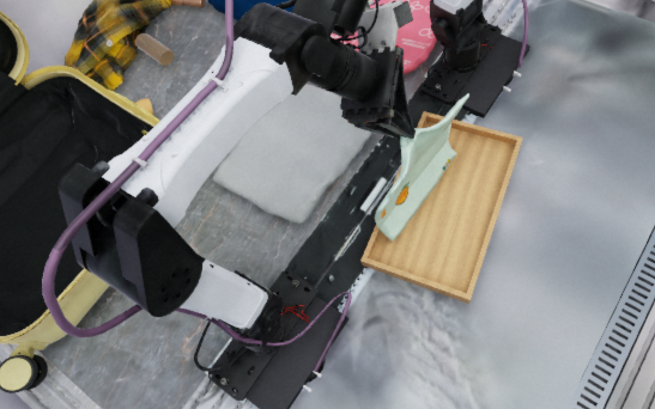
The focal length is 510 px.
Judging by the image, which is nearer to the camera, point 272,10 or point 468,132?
point 272,10

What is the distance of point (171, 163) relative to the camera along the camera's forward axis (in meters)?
0.427

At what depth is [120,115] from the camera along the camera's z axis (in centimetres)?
95.9

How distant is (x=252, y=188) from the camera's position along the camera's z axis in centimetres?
92.7

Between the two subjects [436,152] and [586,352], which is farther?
[436,152]

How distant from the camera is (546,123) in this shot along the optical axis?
88.6cm

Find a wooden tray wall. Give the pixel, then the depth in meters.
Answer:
[481,254], 0.788 meters

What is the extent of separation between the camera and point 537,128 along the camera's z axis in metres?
0.885

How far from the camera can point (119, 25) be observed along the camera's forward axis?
1106 millimetres

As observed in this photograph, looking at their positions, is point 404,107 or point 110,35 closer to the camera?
point 404,107

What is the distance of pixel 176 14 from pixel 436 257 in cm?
81.2

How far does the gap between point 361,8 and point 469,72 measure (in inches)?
17.67

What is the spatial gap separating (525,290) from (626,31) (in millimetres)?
556

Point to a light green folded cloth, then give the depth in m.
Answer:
[432,144], 0.789 m

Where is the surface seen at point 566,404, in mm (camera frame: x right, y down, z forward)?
(336, 281, 704)

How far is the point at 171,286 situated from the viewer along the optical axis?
0.464 m

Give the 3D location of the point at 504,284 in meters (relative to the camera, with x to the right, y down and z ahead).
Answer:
(0.277, 0.124, 0.788)

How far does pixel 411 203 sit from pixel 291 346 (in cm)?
29.4

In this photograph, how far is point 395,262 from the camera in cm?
82.7
